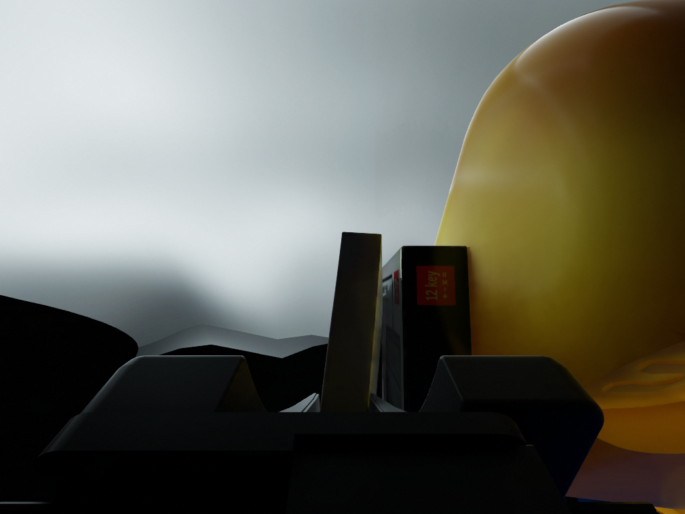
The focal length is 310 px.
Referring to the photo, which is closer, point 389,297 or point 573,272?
point 573,272

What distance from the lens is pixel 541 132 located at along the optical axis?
0.354ft

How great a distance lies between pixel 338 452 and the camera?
0.037m

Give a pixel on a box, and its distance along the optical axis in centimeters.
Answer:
[364,251], 14.4 centimeters

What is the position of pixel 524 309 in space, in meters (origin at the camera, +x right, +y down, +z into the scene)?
(0.068, 0.020, 0.118)

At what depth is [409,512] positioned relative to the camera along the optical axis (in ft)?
0.104

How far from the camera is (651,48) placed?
0.084 meters

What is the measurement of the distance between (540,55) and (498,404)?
0.436 ft

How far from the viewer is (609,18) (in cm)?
10.0

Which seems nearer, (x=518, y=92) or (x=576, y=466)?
(x=576, y=466)

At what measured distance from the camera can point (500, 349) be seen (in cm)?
13.7

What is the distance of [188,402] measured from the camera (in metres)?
0.043

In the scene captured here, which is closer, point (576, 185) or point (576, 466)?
point (576, 466)

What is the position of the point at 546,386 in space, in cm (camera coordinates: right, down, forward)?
(2.9, 1.9, 4.5)

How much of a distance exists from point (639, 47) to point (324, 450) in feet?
0.414

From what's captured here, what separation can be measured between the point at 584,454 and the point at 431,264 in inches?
5.16

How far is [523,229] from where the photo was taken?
4.68 inches
